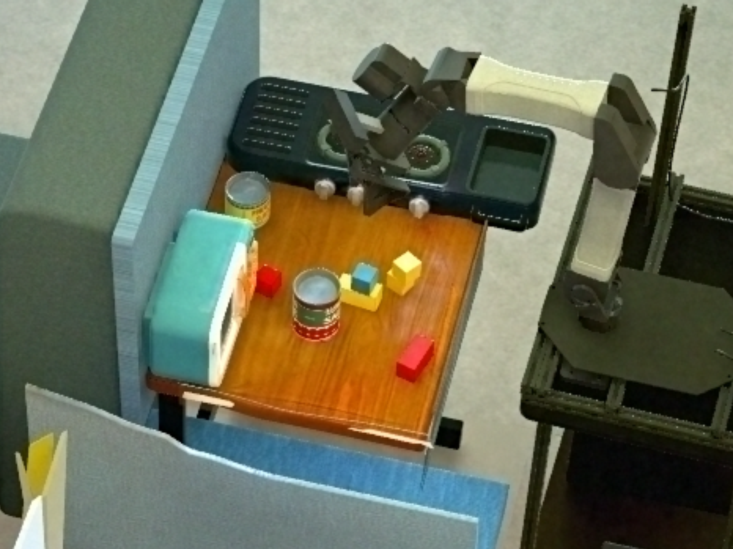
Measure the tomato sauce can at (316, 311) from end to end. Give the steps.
Physical span: about 10.1 cm
Opposite edges: (316, 269), (316, 341)
Apparent span = 341 - 269 = 72 px
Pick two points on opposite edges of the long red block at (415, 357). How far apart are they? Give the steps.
Physical span: about 6.8 cm
Opposite edges: (402, 377), (428, 338)
Apparent span = sqrt((428 - 402)^2 + (377 - 338)^2) = 47 px
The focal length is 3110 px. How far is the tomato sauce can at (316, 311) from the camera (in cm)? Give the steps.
Depth = focal length * physical span / apparent span = 3110 * 10.1 / 72 = 436.3 cm
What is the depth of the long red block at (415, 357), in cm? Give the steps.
Depth = focal length * physical span / apparent span = 3110 * 6.8 / 47 = 450.0 cm
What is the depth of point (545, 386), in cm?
432.4
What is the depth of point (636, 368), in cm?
431.8
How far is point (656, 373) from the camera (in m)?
4.313
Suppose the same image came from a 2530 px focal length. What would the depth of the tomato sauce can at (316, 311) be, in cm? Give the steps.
Depth = focal length * physical span / apparent span = 2530 * 10.1 / 72 = 354.9 cm
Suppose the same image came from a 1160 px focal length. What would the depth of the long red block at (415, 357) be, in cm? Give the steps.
Depth = focal length * physical span / apparent span = 1160 * 6.8 / 47 = 167.8 cm
